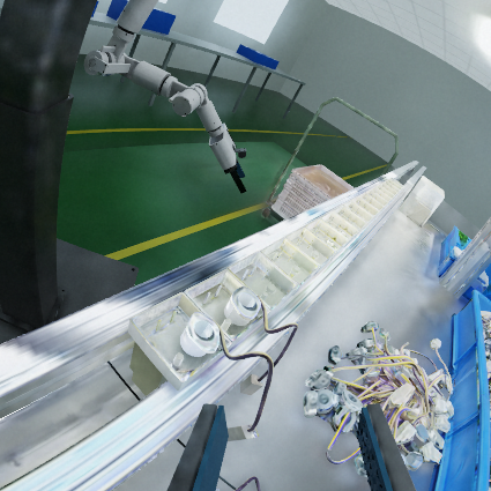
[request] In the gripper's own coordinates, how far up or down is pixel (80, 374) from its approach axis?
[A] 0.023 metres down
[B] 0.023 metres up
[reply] A
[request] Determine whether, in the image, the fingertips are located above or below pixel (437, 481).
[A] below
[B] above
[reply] B
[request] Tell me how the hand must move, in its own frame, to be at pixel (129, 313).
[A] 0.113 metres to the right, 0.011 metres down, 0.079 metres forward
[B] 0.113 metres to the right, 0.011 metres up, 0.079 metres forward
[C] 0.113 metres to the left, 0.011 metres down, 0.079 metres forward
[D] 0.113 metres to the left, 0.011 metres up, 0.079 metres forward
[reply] D
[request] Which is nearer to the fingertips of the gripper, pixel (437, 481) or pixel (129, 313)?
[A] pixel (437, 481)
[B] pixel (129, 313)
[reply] B
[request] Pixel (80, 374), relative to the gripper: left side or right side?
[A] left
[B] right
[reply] A
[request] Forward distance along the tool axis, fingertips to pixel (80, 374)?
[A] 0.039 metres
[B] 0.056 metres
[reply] A
